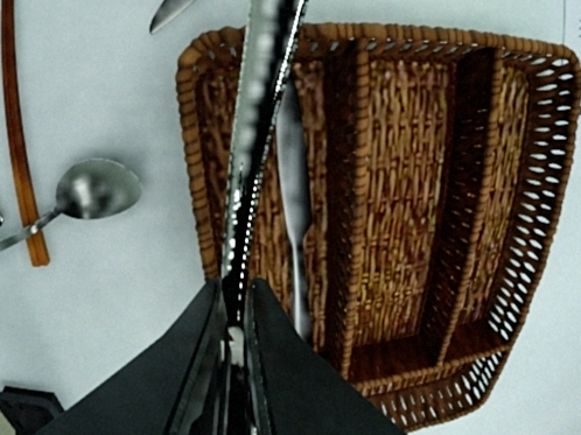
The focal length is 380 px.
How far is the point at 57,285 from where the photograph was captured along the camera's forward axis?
0.781ft

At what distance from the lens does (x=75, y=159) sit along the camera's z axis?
0.202 meters

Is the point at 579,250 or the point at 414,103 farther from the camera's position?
the point at 579,250

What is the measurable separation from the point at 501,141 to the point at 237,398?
234 mm

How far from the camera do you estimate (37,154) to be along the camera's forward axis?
0.195 m

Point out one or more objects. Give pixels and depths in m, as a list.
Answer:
- silver spoon [93, 193]: 0.212 m
- chopstick [13, 91]: 0.171 m
- table knife [301, 189]: 0.225 m
- brown wicker cutlery tray [447, 181]: 0.242 m

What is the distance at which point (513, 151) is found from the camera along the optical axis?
0.790 ft

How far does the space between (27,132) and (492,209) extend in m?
0.329

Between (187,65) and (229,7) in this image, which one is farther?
(229,7)

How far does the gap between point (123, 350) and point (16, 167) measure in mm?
167

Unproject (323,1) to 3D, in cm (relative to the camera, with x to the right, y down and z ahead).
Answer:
(2.0, -12.0, 18.5)

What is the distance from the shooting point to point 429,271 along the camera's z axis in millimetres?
275

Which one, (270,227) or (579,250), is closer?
(270,227)

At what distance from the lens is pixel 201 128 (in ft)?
0.660

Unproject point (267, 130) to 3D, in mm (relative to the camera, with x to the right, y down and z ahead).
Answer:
(-5, -19, 79)

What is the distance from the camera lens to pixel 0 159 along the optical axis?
0.627 ft

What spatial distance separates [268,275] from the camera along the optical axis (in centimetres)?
25.3
